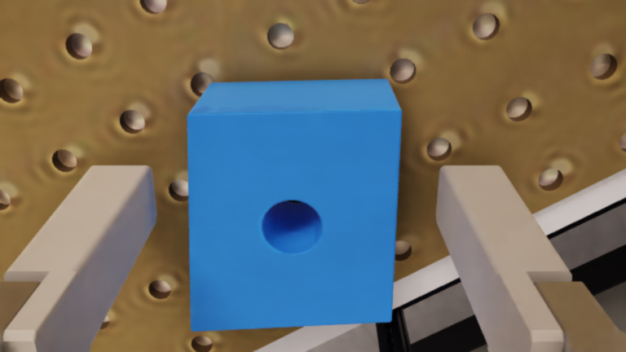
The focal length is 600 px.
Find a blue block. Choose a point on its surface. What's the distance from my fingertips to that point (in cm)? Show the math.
Where the fingertips would meet: at (296, 196), depth ≈ 16.5 cm
Blue block: at (301, 131), depth ≈ 14.3 cm
Ahead = object depth - fingertip depth = 14.3 - 16.5 = -2.2 cm
Right of the fingertips ≈ 0.2 cm
Down from the fingertips ≈ -1.6 cm
Straight-line distance = √(ahead² + right² + down²) = √((-2.2)² + 0.2² + (-1.6)²) = 2.7 cm
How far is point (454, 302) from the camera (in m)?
1.373
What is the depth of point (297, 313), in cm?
16.2
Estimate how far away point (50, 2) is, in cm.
16.4
